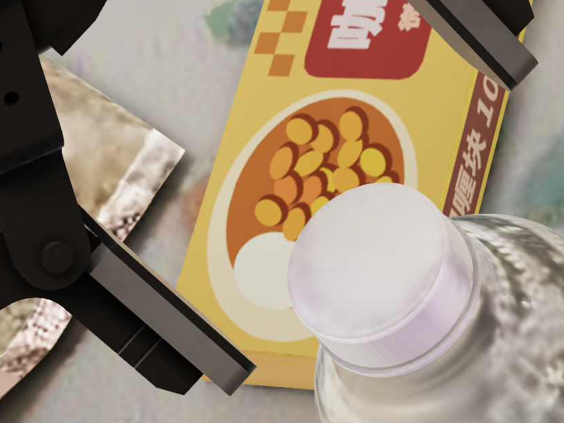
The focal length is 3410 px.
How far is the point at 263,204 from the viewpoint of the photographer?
828 mm

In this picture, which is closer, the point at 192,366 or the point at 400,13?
the point at 192,366

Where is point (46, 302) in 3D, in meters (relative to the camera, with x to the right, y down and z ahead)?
(-0.059, 0.023, 0.862)

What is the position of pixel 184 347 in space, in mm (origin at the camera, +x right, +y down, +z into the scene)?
(-16, 22, 554)

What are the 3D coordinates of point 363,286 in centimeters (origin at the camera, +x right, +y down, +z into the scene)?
(1.4, 1.3, 56.9)

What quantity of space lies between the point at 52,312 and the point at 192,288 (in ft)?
0.167

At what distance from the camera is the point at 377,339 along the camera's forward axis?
56.5 cm

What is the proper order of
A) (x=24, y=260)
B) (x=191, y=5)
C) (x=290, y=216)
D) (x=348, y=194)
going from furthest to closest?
(x=191, y=5) > (x=290, y=216) > (x=348, y=194) > (x=24, y=260)

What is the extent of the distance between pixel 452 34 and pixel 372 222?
0.119ft

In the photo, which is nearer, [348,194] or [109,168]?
[348,194]

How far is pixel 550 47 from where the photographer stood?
840 millimetres

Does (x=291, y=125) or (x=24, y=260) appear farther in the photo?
(x=291, y=125)

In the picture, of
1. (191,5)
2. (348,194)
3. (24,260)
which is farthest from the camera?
(191,5)

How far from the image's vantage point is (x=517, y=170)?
0.828 m

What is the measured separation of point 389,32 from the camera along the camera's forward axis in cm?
83.5

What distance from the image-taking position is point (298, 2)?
2.796 ft

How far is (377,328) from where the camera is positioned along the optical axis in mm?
564

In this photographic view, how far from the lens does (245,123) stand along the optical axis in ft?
2.762

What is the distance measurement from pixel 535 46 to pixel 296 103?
61 millimetres

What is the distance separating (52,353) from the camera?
2.846ft

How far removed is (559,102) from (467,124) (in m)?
0.028

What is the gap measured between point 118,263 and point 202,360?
0.95 inches

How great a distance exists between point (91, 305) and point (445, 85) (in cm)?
28.5
